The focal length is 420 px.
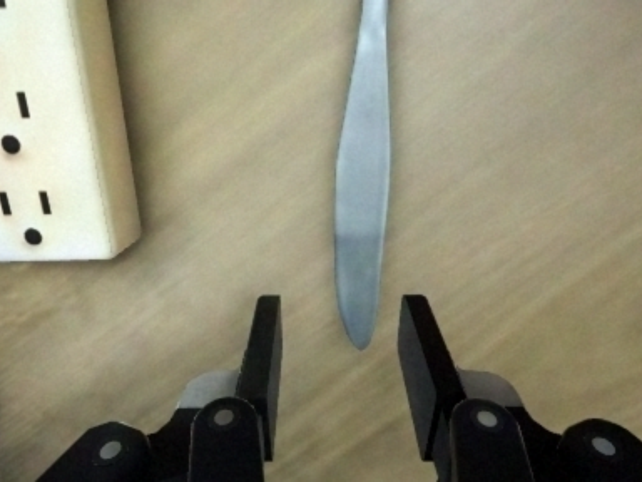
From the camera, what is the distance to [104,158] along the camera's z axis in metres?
0.131

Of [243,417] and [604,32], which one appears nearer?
[243,417]

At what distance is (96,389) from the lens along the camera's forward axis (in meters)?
0.184

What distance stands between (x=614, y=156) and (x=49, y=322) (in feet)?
0.751

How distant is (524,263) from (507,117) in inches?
2.24

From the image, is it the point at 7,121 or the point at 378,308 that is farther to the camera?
the point at 378,308

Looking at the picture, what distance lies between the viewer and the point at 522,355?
7.09 inches

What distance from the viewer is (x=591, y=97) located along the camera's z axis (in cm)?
14.8

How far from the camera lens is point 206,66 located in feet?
0.471

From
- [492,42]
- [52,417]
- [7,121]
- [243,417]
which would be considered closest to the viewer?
[243,417]

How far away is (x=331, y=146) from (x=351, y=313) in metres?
0.067

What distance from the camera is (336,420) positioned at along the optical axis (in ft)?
0.623

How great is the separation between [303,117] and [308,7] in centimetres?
3.5

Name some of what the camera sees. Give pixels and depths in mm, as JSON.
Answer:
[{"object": "silver utensil", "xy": [355, 206], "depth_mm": 156}, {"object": "white power strip", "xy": [47, 193], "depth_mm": 129}]

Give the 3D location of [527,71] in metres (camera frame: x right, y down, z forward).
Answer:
(0.071, -0.058, 0.145)

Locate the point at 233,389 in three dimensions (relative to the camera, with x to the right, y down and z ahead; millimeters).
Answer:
(-19, 32, 90)

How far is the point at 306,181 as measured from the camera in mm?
156

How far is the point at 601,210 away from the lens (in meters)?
0.161
